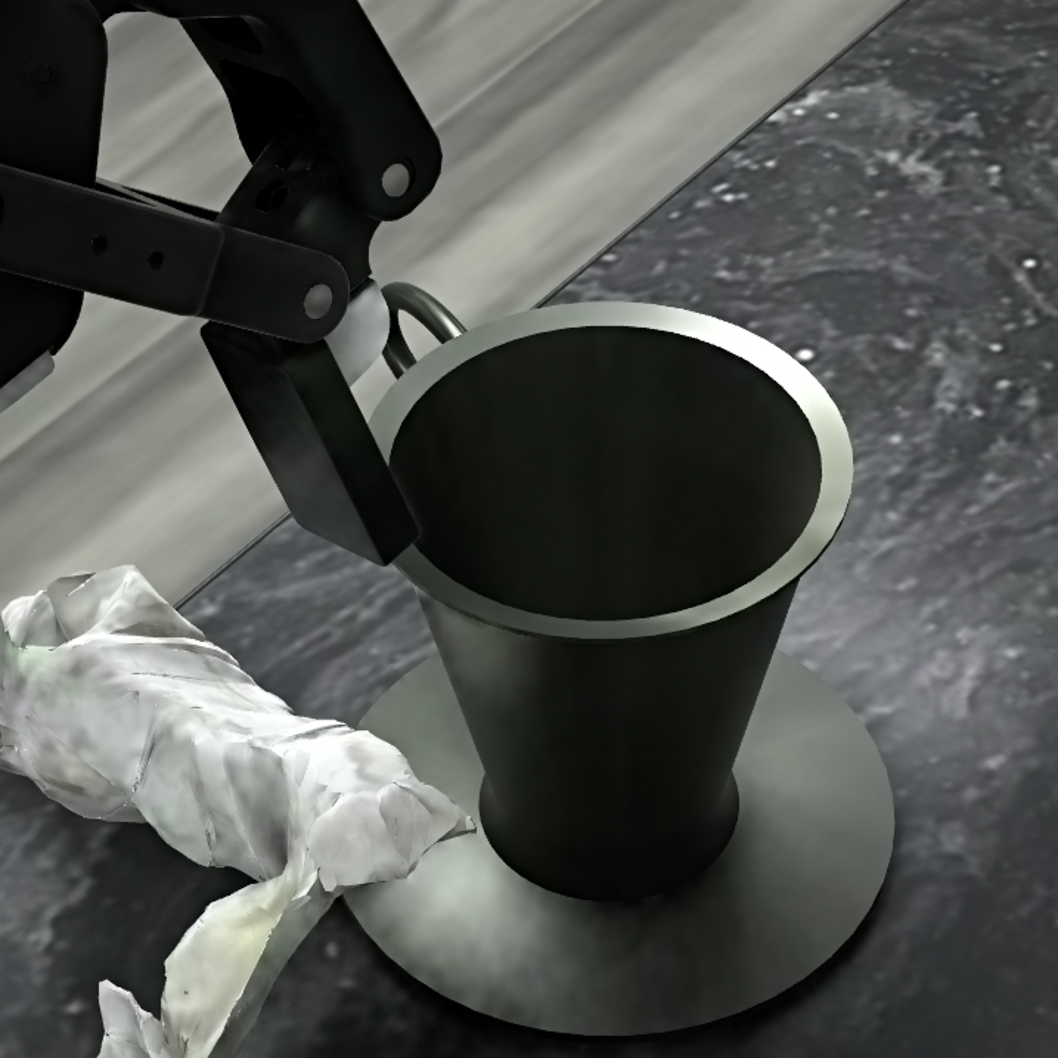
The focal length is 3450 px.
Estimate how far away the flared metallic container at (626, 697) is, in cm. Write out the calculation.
True size: about 11.3 cm
Edges: (607, 1042), (649, 304)
Size in pixels = sqrt((649 - 607)^2 + (1042 - 304)^2) = 739 px
Depth = focal length * true size / size in pixels = 3450 * 11.3 / 739 = 52.8 cm
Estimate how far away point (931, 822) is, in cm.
55.7
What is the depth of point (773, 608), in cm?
49.8
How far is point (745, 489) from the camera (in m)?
0.530
